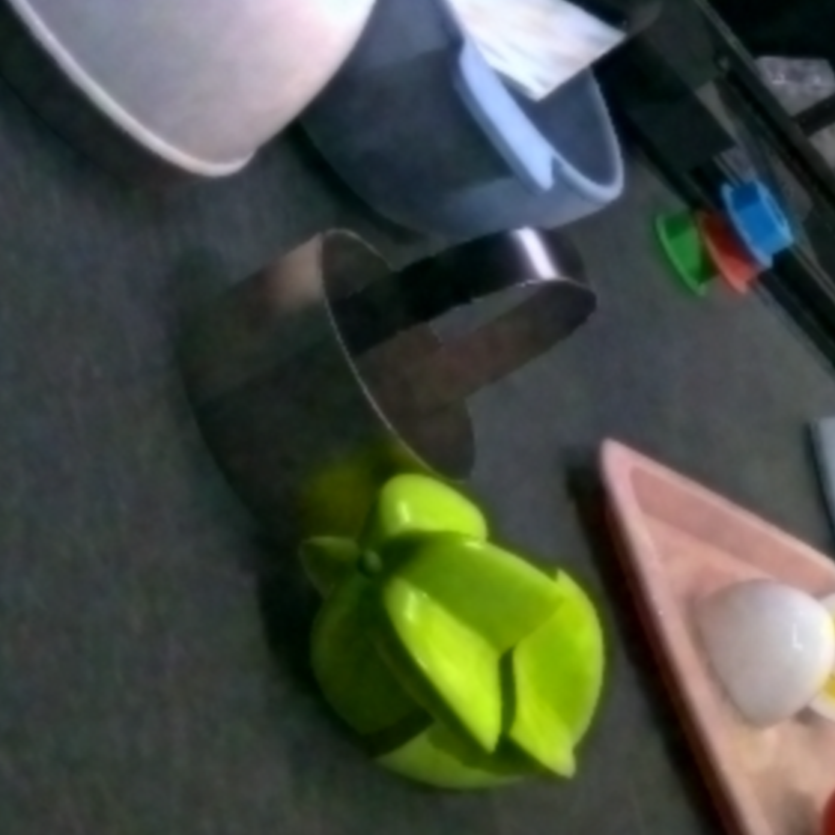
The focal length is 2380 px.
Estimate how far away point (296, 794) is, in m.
0.41
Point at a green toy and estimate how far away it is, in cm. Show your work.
Location: (445, 639)
Edge pixels: (331, 537), (500, 700)
Apparent size = sqrt((500 - 331)^2 + (700 - 537)^2) = 235 px
Physical size ≈ 4.2 cm
Distance = focal length * physical size / apparent size = 2380 * 4.2 / 235 = 42.5 cm
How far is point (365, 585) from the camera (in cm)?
42.6
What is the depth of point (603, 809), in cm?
53.0
